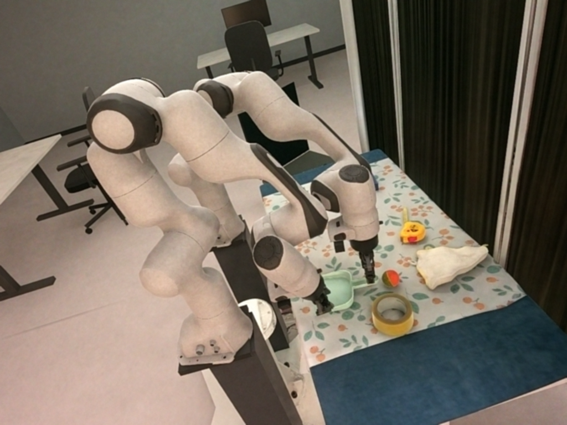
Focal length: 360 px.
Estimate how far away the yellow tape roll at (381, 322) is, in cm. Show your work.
True span ≈ 11.1 cm
Edge pixels: (390, 293), (395, 336)
Span in the image = √((395 − 390)² + (336 − 293)²) = 43 px
Distance = focal length × true span / span in the image = 360 × 11.1 / 43 = 92.9 cm
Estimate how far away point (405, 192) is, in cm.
139.4
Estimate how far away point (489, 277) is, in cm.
99.2
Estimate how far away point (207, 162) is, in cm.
69.2
